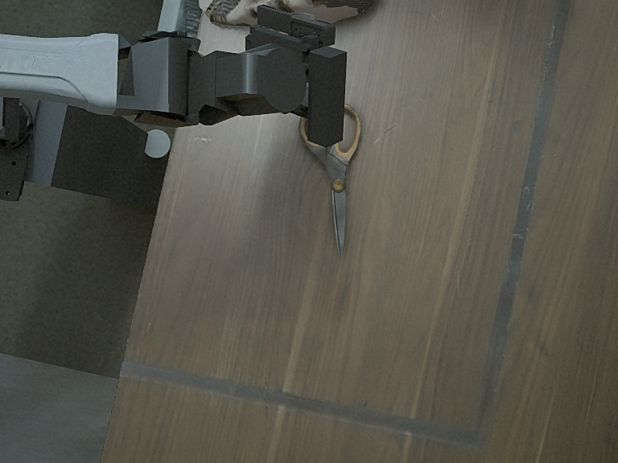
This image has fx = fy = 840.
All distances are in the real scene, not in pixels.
Question: How far is the spot at pixel [240, 177] to the spot at pixel [385, 67]? Answer in a sentence.
Answer: From the spot at pixel [240, 177] to the spot at pixel [385, 67] it is 242mm.

Question: At what distance from the camera does the spot at pixel [33, 68] appear? Answer in a sentence.
Answer: Seen from the camera, the spot at pixel [33, 68] lies at a depth of 699mm.

Question: Nearer to camera: the spot at pixel [36, 275], or the spot at pixel [442, 219]? Answer in a sentence.
Answer: Comparing how far the spot at pixel [36, 275] and the spot at pixel [442, 219] are from the camera, the nearer is the spot at pixel [442, 219].

Question: Quick one: depth of the spot at pixel [240, 177]? Answer in a sentence.
Answer: From the viewpoint of this photo, the spot at pixel [240, 177] is 1113mm away.

